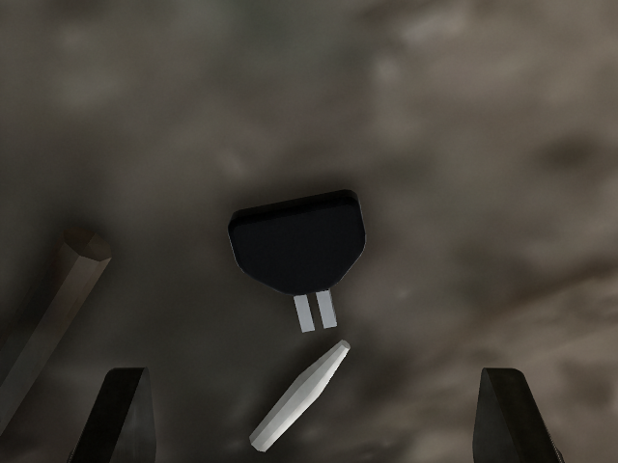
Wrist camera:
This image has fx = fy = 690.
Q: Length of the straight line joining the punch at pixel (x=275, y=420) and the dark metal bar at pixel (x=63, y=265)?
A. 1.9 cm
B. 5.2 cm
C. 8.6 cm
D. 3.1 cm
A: C. 8.6 cm
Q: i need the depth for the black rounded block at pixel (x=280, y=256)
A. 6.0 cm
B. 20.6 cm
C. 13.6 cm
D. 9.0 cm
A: B. 20.6 cm
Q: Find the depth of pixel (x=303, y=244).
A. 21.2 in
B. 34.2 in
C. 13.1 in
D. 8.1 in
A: D. 8.1 in
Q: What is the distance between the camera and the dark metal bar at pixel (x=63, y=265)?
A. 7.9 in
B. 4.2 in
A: A. 7.9 in
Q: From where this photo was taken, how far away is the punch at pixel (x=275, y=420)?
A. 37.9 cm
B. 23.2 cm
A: B. 23.2 cm
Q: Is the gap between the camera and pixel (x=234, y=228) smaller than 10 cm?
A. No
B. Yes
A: A. No
